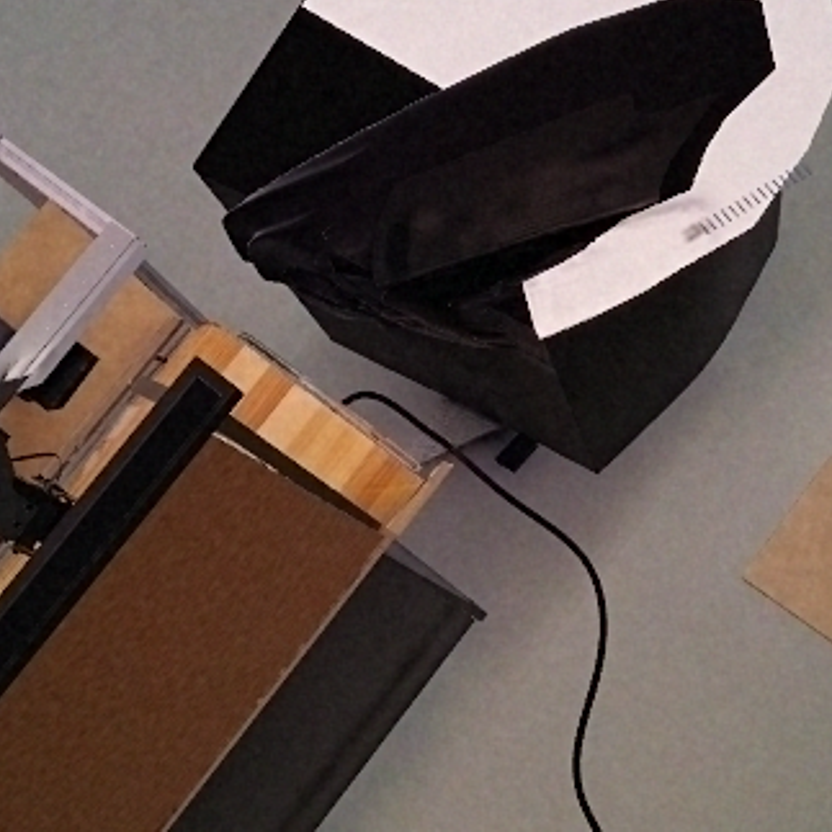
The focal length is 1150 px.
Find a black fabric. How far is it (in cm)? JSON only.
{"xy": [400, 186], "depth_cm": 100.7}
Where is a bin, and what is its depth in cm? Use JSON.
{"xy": [562, 392], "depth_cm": 113.7}
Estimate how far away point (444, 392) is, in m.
1.480
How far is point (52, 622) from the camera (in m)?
0.558
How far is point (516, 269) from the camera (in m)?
0.990
